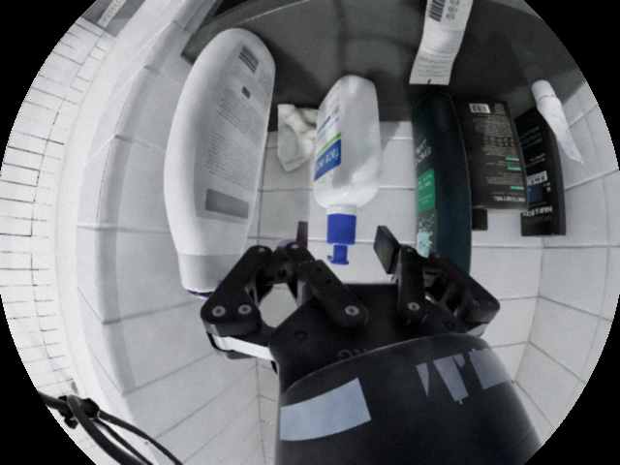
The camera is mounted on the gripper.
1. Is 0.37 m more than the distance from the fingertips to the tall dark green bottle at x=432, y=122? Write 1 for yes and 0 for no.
1
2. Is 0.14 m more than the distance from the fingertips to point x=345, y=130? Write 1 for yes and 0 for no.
1
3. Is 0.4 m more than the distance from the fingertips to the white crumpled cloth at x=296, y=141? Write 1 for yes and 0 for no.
1
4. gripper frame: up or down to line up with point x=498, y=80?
up
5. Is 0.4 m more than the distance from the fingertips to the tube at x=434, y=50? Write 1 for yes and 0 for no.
1
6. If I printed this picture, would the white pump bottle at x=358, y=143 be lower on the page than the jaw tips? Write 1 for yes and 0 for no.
0
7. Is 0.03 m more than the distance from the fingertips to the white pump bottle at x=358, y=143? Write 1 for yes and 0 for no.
0
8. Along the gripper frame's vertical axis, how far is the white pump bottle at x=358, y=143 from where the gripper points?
0.068 m up
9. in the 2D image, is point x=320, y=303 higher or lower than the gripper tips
lower
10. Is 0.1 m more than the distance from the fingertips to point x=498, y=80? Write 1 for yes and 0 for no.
0
